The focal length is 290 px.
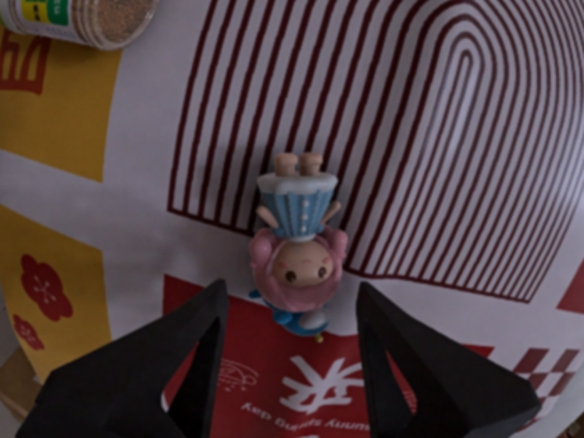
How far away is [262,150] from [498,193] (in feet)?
0.364

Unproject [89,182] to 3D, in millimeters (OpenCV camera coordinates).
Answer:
(-100, -17, 122)

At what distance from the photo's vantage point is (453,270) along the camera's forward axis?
0.428ft

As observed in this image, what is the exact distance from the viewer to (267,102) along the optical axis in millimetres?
108

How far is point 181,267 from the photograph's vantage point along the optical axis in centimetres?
13.6

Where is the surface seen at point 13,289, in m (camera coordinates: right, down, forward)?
(-0.220, 0.057, 0.154)

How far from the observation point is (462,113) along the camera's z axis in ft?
0.334

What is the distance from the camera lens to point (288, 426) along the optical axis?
0.165m

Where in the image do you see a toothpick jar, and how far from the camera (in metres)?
(107,2), 0.064 metres

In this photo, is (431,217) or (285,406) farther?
(285,406)

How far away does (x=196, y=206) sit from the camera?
124 mm

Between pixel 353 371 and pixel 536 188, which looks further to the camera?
pixel 353 371

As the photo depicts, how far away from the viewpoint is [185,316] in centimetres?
7.4

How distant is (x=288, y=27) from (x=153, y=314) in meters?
0.158

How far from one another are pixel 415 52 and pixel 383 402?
12.5 centimetres

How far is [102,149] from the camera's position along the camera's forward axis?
4.55 inches

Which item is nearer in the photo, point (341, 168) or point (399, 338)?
point (399, 338)
